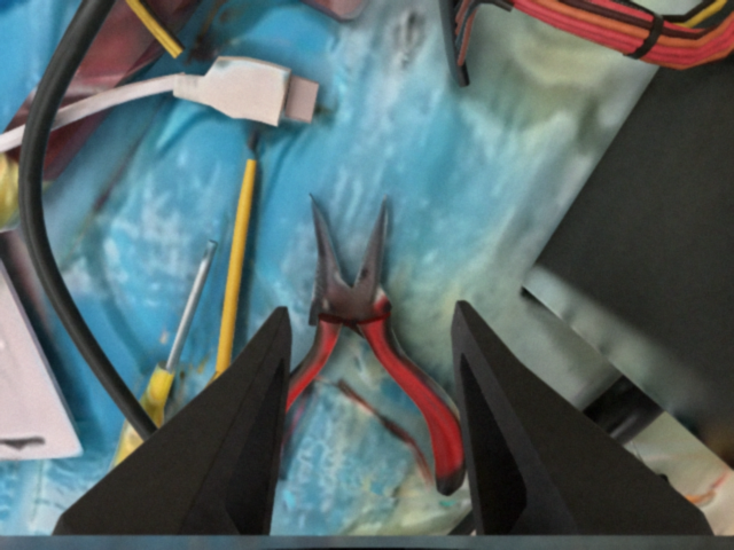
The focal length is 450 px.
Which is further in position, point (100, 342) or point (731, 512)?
point (731, 512)

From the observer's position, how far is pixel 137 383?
0.654 feet

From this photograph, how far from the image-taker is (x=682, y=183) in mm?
122

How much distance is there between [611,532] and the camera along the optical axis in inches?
2.39

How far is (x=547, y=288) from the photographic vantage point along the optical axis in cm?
16.3

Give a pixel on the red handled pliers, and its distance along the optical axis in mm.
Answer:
[326, 314], 182 mm

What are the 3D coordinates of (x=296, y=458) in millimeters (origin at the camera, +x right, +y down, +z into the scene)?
(-33, 86, 209)

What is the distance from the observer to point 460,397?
4.94 inches

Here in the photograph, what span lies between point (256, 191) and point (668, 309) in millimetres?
141

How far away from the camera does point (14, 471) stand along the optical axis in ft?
0.69

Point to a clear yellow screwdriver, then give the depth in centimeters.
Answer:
[162, 372], 18.3 centimeters

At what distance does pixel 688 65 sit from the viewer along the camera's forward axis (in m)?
0.12

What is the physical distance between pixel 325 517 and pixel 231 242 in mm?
140

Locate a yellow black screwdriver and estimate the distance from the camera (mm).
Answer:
[221,356], 183 mm

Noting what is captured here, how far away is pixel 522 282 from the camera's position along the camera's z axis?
18.4 centimetres

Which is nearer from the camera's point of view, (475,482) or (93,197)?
(475,482)

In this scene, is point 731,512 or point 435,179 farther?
point 731,512

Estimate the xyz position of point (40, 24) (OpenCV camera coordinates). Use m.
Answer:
(-0.117, -0.090, 0.161)

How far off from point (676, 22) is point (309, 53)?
4.45 inches

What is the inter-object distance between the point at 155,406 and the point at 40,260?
2.80 inches

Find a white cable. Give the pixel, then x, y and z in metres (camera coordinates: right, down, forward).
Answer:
(240, 97), at (-0.044, -0.061, 0.155)
